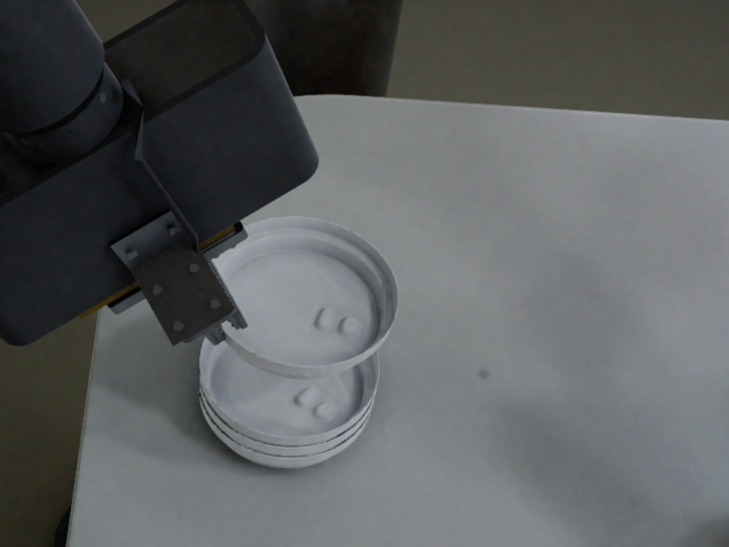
The range from the camera to pixel x=457, y=294 is 0.67 m.
The depth of pixel x=611, y=266 exceeds that of pixel x=128, y=269 by 0.28 m.
Pixel x=611, y=266 and pixel x=128, y=269 sit about 0.37 m from each other.
The estimated depth of pixel x=196, y=326 from the camera is 0.42 m.
From where the picture was taken, pixel x=689, y=250 is about 0.73 m away.
The camera sees pixel x=657, y=172 at a depth of 0.78 m.
As the crow flies, pixel x=689, y=250 to pixel x=565, y=273 is 0.09 m.
Pixel x=565, y=273 has a depth from the camera of 0.70 m.
